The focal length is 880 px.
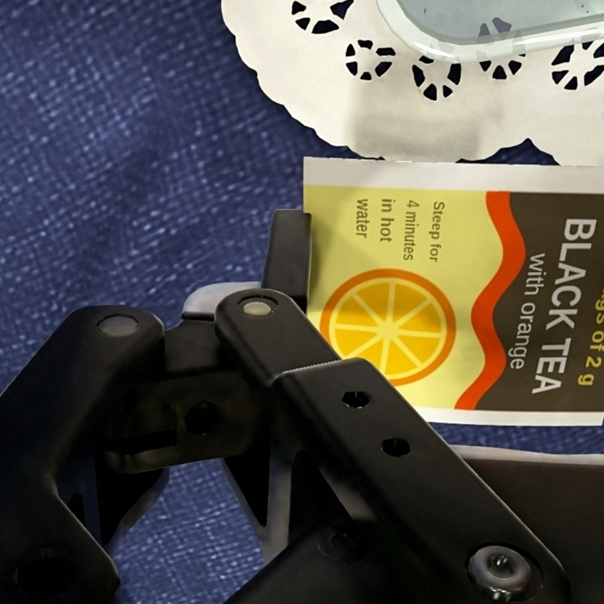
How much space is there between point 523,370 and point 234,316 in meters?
0.078

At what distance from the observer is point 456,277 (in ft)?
0.542

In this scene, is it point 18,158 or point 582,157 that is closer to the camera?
point 582,157

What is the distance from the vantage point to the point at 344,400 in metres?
0.098

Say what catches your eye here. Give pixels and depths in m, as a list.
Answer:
- clear plastic container (517, 20): 0.167 m

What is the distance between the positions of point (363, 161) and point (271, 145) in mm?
77

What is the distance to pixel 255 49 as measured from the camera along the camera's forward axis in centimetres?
21.0

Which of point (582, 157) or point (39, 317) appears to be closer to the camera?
point (582, 157)

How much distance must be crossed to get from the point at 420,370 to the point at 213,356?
0.066 m

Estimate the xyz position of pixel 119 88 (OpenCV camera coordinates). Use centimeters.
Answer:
(-4.8, -5.6, 22.9)

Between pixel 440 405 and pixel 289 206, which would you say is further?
pixel 289 206

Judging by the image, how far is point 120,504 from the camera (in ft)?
0.396

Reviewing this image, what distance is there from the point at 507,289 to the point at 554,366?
2.1 centimetres

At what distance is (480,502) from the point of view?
84mm

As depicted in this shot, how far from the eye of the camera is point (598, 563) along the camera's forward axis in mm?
87

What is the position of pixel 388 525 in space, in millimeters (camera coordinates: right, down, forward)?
(8, 21, 82)

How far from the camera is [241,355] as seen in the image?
0.114 metres

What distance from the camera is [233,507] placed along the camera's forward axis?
0.294 metres
